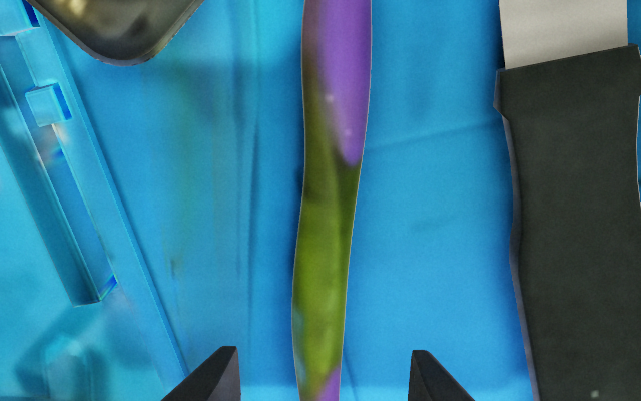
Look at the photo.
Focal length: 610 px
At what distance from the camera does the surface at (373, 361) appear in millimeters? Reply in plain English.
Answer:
The z-distance from the camera to the surface at (373, 361) is 141mm.
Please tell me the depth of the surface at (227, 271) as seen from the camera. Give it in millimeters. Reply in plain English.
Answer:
The distance from the camera to the surface at (227, 271) is 134mm.
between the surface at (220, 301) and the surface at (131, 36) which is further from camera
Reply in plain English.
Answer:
Measured from the camera, the farther of the surface at (220, 301) and the surface at (131, 36) is the surface at (220, 301).
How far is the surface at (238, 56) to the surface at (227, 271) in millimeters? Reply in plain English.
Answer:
The vector from the surface at (238, 56) to the surface at (227, 271) has a length of 46mm.
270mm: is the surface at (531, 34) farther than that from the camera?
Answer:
no
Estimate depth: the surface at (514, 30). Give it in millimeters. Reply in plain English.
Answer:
The surface at (514, 30) sits 107mm from the camera.
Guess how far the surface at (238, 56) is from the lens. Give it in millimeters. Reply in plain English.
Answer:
The z-distance from the camera to the surface at (238, 56) is 117mm.
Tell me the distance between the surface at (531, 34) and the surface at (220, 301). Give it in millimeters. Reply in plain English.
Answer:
Straight-line distance, the surface at (531, 34) to the surface at (220, 301): 84mm.
